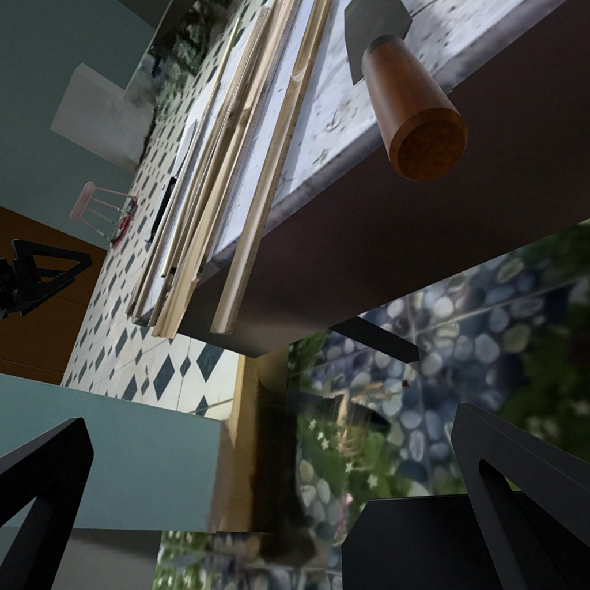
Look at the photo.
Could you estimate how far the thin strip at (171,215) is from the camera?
59.3 centimeters
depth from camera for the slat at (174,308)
42.7 centimeters
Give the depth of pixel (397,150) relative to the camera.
18.0 centimeters
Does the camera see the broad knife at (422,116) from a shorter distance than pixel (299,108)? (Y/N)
Y
